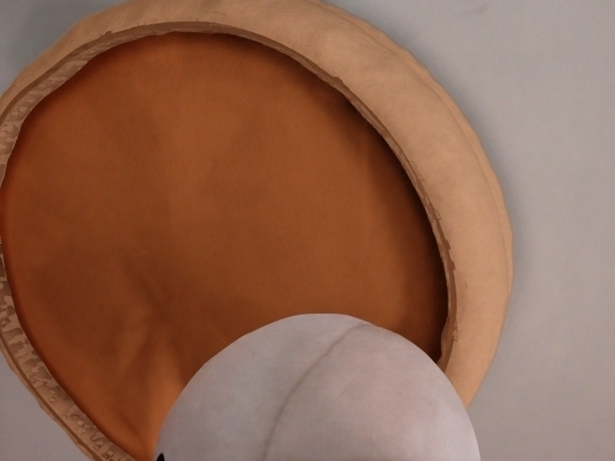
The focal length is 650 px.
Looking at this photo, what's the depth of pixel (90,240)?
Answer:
0.260 m
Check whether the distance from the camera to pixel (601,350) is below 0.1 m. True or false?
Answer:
false
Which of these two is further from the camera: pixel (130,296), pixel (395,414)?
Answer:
pixel (130,296)
